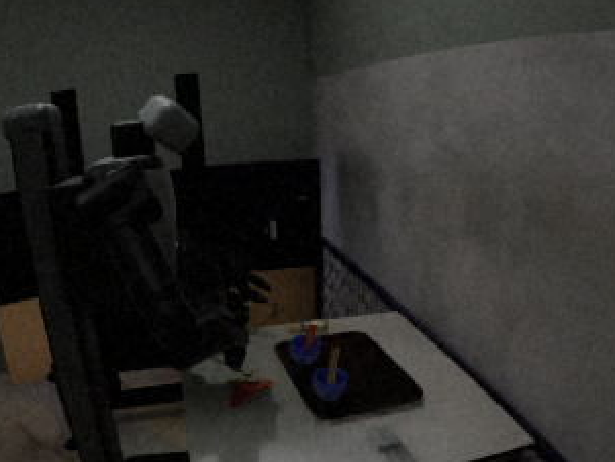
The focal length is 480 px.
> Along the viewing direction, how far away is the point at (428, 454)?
Roughly 94.4 cm.
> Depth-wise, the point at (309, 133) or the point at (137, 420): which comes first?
The point at (137, 420).
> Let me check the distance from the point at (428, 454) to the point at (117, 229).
Roughly 78.5 cm.
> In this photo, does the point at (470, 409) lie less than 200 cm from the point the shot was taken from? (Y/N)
Y.
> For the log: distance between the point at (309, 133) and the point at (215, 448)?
Roughly 215.5 cm.
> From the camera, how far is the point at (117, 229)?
Roughly 76.4 cm.
